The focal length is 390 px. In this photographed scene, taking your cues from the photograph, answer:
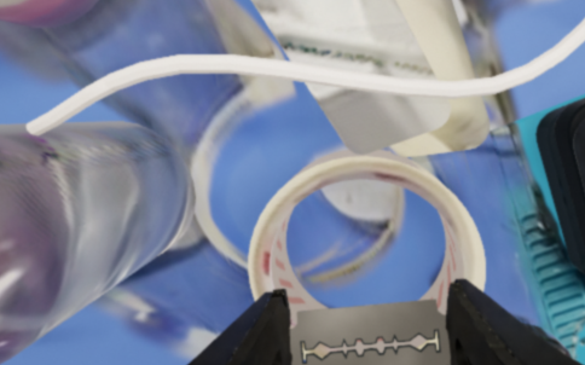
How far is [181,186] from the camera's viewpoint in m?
0.17

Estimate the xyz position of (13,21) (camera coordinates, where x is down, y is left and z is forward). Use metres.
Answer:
(-0.057, 0.098, 0.165)

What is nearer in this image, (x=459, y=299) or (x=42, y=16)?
(x=459, y=299)

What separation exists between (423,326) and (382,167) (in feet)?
0.19

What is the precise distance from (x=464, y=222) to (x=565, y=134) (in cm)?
4.9

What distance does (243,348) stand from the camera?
0.07m

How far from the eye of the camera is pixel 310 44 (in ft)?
0.32

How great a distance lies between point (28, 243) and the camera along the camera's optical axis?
95mm

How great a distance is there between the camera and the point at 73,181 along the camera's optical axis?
11.4 centimetres

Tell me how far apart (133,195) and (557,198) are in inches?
6.34

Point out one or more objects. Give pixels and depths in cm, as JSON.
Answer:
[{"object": "silver razor blade", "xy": [416, 316], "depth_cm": 9.1}, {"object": "black slab", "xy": [545, 122], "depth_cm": 14.2}]

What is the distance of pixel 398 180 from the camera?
0.13 m

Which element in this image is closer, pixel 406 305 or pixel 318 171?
pixel 406 305

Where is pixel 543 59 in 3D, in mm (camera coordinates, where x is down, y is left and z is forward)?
(-29, -59, 84)

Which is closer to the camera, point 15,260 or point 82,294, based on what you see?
point 15,260

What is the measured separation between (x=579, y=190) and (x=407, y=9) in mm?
91

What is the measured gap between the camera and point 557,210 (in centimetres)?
15.0

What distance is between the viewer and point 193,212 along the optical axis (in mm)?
179
